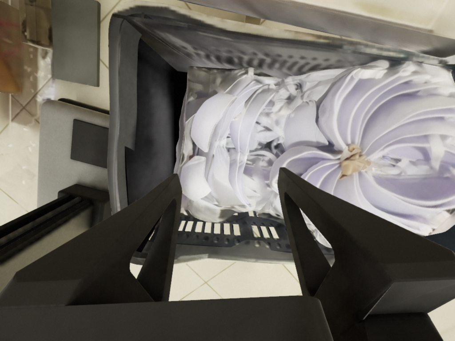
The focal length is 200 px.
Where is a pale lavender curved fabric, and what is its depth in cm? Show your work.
Position in the image: (241, 132)
Endpoints: (235, 193), (256, 89)
Span in pixels = √((256 - 235)² + (193 - 89)²) = 106 px
True span ≈ 19.4 cm
Depth = focal length · true span / span in pixels = 200 · 19.4 / 106 = 36.6 cm
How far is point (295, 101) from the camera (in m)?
0.373
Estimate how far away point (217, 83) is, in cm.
39.3
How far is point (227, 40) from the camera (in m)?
0.254
